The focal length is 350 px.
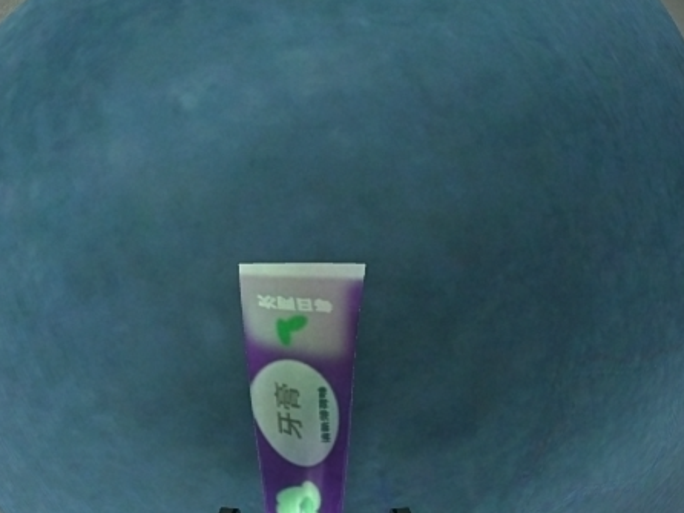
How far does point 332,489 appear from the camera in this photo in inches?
4.66

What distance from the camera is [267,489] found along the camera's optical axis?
119 millimetres

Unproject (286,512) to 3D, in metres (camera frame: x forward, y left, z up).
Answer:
(0.113, 0.021, -0.103)

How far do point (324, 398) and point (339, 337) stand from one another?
0.025 metres

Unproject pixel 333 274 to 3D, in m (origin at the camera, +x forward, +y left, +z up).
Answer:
(0.141, 0.003, -0.007)

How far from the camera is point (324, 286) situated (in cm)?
13.9

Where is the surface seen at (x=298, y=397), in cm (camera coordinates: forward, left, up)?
(12.5, 1.6, -5.3)

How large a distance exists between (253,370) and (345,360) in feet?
0.121

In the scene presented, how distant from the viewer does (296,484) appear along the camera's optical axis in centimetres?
11.5

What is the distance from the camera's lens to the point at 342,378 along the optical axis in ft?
0.428

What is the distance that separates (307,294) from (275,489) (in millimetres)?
82

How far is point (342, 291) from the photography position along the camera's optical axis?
14.0 cm

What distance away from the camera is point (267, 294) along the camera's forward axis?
0.450ft

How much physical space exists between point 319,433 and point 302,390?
0.061ft

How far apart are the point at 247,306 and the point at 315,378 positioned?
0.130ft

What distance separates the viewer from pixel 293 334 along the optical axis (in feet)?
0.434

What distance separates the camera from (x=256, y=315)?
0.135 m
